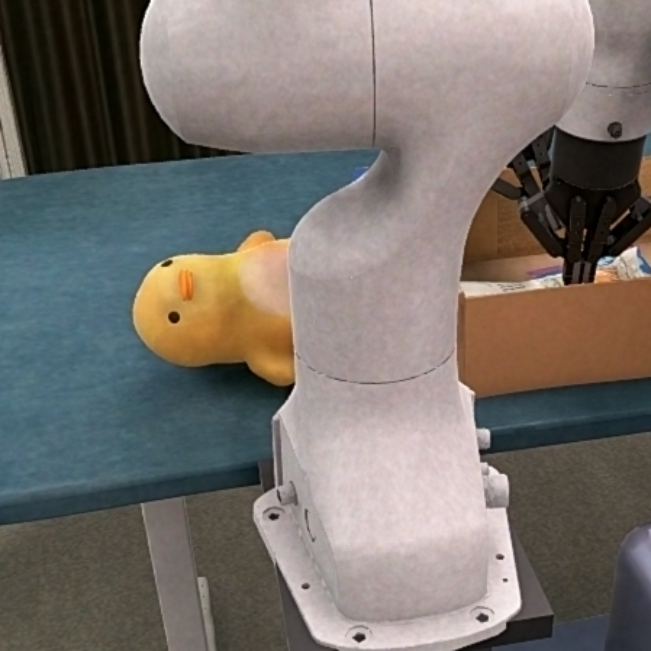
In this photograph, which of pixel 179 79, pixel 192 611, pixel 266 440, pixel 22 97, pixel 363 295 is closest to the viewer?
pixel 179 79

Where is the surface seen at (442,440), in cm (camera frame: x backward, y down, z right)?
(-65.2, 7.4, 7.6)

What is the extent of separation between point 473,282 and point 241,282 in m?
0.283

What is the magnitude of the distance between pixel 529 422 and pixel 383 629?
28.4cm

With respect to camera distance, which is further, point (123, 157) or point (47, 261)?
point (123, 157)

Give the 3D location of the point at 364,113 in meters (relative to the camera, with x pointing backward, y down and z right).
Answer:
(-0.556, -0.115, 0.021)

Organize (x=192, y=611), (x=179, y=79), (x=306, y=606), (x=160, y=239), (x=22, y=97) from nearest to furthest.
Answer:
(x=179, y=79)
(x=306, y=606)
(x=160, y=239)
(x=192, y=611)
(x=22, y=97)

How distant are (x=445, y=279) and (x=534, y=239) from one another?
516mm

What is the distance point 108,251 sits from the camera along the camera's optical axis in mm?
1184

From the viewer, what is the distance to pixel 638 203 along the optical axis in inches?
34.94

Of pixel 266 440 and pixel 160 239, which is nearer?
pixel 266 440

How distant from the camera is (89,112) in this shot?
1697 millimetres

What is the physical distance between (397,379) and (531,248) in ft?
1.713

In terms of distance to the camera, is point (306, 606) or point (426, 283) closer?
point (426, 283)

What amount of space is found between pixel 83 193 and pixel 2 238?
14.7 cm

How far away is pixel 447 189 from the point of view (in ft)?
1.892

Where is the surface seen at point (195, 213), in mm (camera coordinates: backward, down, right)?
(-1266, -137, -161)

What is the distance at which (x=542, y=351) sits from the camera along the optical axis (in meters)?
0.878

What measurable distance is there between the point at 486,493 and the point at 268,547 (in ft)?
0.521

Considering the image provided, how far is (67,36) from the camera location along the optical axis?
1637 millimetres

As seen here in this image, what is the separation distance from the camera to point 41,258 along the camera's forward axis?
3.856 ft

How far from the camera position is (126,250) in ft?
3.887

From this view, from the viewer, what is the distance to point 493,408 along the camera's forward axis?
0.875 meters
